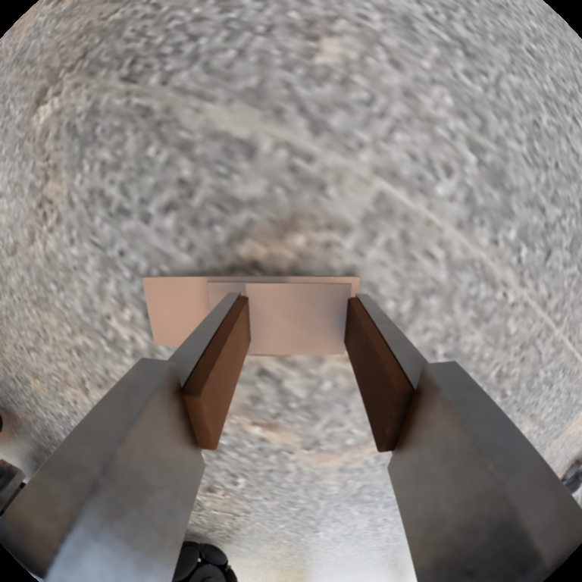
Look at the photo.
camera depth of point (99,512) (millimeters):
13
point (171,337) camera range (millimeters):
103
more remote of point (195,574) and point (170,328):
point (195,574)
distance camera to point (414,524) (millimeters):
26
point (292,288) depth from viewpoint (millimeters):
78
